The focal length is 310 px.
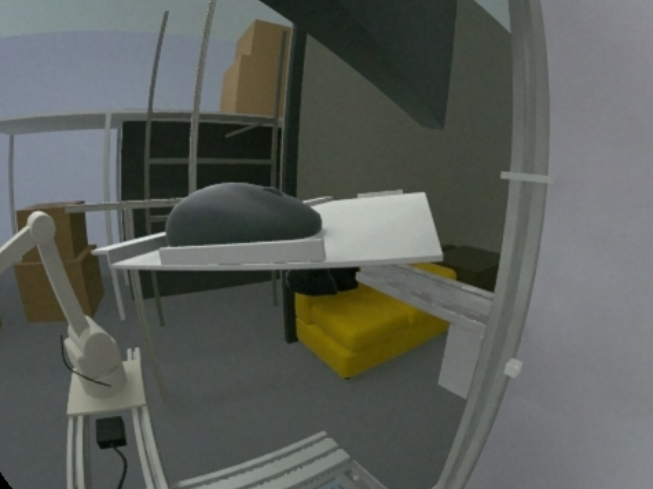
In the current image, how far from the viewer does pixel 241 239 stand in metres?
0.149

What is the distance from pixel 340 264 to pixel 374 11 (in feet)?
0.271

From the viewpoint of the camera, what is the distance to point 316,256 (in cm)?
10.3

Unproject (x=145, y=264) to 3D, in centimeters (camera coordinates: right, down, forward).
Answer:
(-9.1, 1.1, 13.5)

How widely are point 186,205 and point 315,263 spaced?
0.099m

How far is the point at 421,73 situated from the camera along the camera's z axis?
0.443 ft

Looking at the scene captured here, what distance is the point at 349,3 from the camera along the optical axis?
0.060m

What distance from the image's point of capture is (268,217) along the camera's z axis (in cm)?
14.8

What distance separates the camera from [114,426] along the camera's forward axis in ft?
1.144

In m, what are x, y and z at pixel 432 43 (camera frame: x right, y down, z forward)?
(0.059, -0.118, 0.144)

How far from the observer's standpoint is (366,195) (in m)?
0.539

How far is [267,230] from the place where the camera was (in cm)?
14.7

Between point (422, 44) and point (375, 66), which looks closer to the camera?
point (375, 66)

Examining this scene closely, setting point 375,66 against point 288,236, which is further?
point 288,236

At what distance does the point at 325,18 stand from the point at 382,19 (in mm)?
25

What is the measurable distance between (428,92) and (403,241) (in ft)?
0.330

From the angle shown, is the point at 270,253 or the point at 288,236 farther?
the point at 288,236

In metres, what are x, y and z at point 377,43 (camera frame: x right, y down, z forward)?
(0.014, -0.063, 0.081)

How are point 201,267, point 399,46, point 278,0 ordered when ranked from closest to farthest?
point 278,0
point 399,46
point 201,267

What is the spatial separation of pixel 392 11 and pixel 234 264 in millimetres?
111

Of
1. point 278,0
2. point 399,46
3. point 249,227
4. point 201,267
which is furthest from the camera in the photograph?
point 249,227

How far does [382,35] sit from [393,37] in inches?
0.48

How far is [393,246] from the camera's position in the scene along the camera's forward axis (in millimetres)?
112
